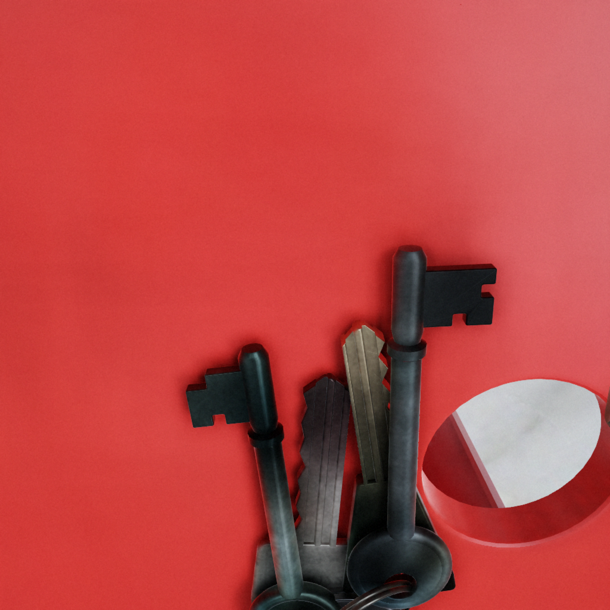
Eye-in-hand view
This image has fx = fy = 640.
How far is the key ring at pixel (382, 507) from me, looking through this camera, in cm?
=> 11.2
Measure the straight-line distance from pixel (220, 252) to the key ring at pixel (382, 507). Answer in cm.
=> 5.3
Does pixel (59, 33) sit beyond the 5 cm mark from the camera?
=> yes
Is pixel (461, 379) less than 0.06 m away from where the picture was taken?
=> no
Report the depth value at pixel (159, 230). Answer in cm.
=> 9.4
